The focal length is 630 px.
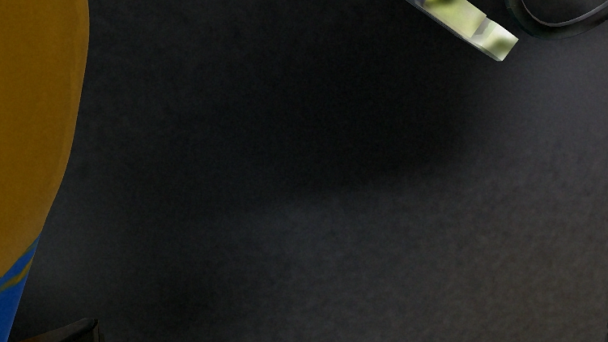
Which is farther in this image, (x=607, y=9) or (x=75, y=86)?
(x=607, y=9)

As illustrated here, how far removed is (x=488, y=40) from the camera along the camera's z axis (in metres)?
0.261

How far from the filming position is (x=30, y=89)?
0.172 metres

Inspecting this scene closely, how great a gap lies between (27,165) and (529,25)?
0.745 feet

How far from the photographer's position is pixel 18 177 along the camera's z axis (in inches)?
6.78

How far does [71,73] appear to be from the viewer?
0.197m

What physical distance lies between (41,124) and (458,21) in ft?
0.540

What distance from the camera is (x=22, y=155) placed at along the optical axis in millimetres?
172

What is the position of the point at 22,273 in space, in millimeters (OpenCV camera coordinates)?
(-98, 36, 220)

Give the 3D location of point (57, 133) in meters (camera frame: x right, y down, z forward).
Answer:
(-0.074, -0.011, 0.191)

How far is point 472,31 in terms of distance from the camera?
10.18 inches

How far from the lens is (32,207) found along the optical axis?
0.187m

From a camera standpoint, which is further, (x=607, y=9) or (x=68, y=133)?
(x=607, y=9)

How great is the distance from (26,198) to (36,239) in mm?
48

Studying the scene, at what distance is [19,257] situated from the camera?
0.209 metres

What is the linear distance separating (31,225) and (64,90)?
0.043 meters

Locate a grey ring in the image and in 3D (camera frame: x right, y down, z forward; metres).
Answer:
[546, 29], at (0.114, -0.066, 0.294)
